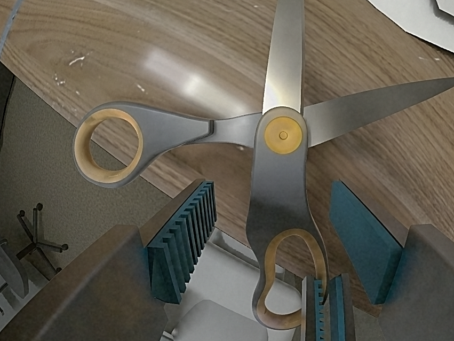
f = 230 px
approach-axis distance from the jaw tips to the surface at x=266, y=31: 0.080 metres.
